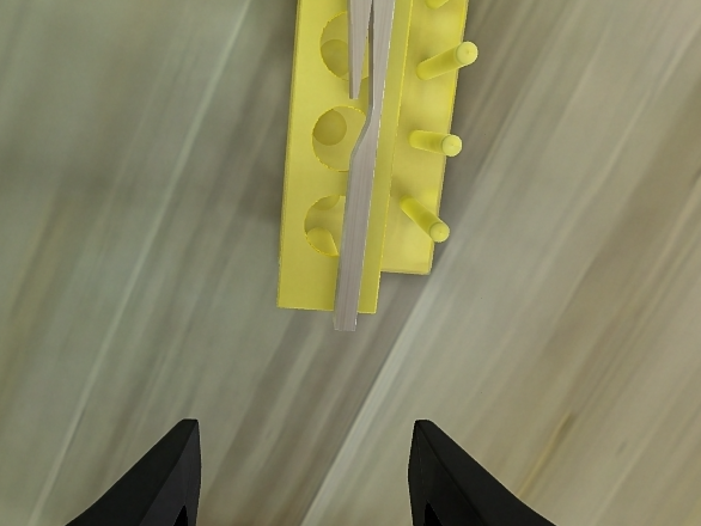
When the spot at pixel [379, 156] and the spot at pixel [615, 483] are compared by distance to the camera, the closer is the spot at pixel [379, 156].
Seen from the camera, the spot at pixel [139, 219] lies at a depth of 30.1 cm.
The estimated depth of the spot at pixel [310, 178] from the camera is 21.8 cm.
